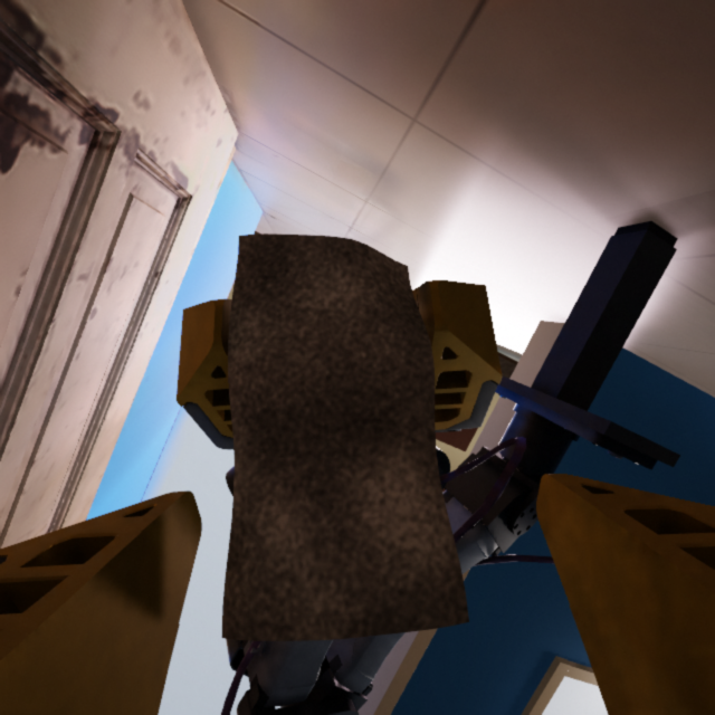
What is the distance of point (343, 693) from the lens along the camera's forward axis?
319 mm

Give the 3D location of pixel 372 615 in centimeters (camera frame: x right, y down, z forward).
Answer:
(0.3, 5.7, 7.8)

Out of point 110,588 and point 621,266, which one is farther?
point 621,266

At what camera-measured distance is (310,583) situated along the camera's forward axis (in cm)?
8.0

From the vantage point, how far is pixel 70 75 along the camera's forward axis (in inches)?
9.87

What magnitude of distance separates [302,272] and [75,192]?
0.35 metres

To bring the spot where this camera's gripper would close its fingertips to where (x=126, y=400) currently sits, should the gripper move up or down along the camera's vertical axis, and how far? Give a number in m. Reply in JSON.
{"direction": "down", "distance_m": 0.042}

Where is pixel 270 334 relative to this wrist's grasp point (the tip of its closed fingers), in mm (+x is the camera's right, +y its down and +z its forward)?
(-26, -42, 3)

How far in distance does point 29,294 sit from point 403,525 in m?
0.40

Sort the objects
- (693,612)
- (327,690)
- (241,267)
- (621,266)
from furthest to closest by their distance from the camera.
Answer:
(621,266)
(327,690)
(241,267)
(693,612)

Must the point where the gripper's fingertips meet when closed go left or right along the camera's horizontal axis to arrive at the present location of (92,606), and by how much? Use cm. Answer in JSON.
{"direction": "left", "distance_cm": 4.4}

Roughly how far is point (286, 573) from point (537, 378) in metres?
0.39

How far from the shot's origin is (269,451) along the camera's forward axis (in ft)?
0.29

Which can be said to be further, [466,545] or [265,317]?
[466,545]

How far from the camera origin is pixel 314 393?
3.56 inches

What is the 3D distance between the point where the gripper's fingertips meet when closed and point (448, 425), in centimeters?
5.7

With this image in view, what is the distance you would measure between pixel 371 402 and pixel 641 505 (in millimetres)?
59

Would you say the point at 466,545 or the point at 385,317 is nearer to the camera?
the point at 385,317

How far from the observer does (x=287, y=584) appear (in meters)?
0.08

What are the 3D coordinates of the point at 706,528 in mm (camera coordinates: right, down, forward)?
(62, 30, 62)

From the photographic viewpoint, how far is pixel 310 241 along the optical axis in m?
0.10

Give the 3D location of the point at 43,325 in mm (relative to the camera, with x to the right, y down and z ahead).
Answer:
(-303, -31, 340)

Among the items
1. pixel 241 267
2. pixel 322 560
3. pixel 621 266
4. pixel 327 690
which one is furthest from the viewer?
pixel 621 266

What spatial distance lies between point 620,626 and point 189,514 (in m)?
0.09

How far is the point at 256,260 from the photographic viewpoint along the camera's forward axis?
103 mm

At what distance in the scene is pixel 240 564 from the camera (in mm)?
83

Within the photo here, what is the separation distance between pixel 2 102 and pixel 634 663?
15.19 inches
